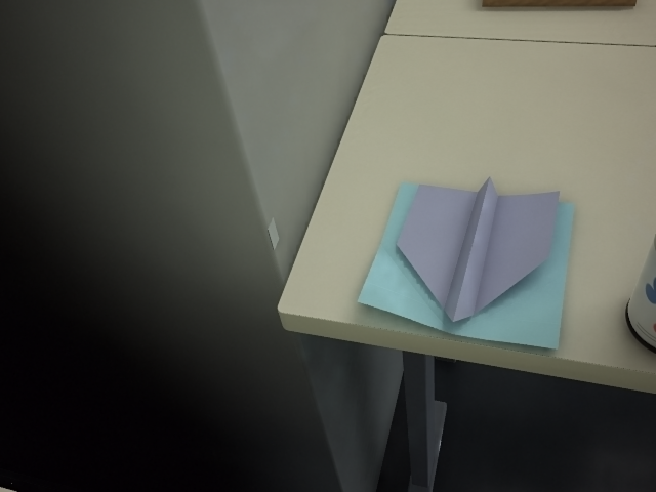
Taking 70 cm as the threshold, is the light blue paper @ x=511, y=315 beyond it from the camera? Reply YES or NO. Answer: NO
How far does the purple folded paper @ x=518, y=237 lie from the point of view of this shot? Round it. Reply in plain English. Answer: From where the picture was taken, the purple folded paper @ x=518, y=237 is about 51 cm away.
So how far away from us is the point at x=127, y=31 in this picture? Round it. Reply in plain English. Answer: The camera's distance to the point at x=127, y=31 comes out to 37 cm.
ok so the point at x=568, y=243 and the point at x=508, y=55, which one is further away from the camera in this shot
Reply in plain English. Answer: Ranking the point at x=568, y=243 and the point at x=508, y=55 by depth, the farther comes out as the point at x=508, y=55.
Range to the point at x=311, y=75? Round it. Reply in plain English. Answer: The range from the camera to the point at x=311, y=75 is 54 cm.
